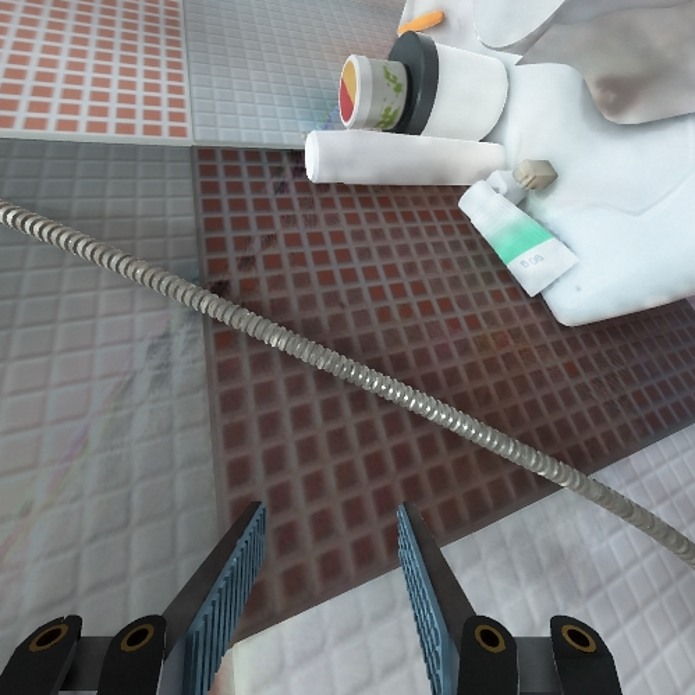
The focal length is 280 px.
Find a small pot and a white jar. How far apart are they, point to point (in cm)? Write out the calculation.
Small pot: pixel (369, 94), depth: about 25.0 cm
White jar: pixel (458, 98), depth: about 27.5 cm
Gap in the image plane: about 9.2 cm
Depth gap = 27.5 - 25.0 = 2.5 cm
Total distance = sqrt(gap in the image plane^2 + depth gap^2) = sqrt(9.2^2 + 2.5^2) = 9.5 cm
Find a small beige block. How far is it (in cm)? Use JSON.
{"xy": [529, 180], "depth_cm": 25.4}
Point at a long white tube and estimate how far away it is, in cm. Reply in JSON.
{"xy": [355, 163], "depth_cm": 24.8}
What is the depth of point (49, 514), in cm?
14.5
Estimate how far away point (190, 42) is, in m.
0.33
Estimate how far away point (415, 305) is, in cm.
25.5
